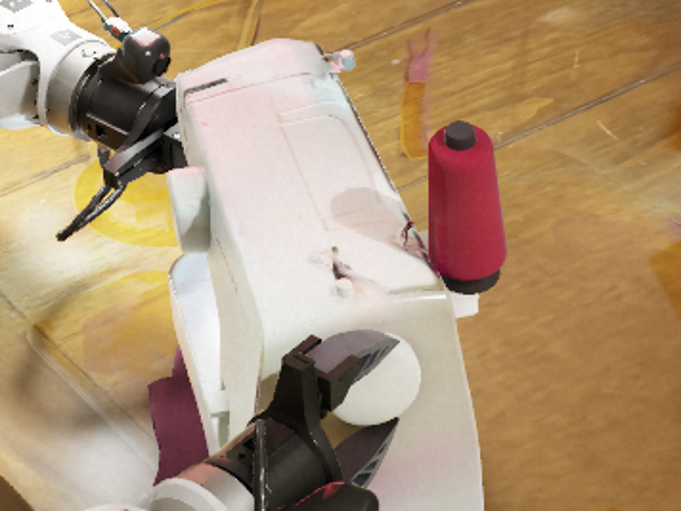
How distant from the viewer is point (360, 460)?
2062 mm

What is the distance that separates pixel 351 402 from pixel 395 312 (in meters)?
0.066

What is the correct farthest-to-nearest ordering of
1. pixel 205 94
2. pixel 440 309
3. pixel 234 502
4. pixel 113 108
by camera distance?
1. pixel 113 108
2. pixel 205 94
3. pixel 440 309
4. pixel 234 502

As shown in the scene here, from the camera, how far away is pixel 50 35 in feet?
8.048

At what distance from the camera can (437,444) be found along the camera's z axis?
2.134 m

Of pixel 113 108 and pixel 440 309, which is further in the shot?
pixel 113 108

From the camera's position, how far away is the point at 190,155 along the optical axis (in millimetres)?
2246

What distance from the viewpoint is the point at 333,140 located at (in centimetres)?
218.3

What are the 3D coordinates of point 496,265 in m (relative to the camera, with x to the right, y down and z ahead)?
(0.102, 0.006, 2.070)

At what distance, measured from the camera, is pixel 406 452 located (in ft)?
6.993

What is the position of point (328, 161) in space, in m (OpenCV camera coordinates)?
(-0.008, -0.064, 2.165)

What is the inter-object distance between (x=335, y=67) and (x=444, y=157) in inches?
9.43

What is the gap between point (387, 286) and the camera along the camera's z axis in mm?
2059

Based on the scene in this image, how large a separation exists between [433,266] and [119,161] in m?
0.385

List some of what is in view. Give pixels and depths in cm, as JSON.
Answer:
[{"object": "red thread cone", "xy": [469, 215], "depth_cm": 203.9}]

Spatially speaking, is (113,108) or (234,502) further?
(113,108)

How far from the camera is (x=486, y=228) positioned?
205.0cm

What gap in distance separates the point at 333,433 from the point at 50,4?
53.5 centimetres
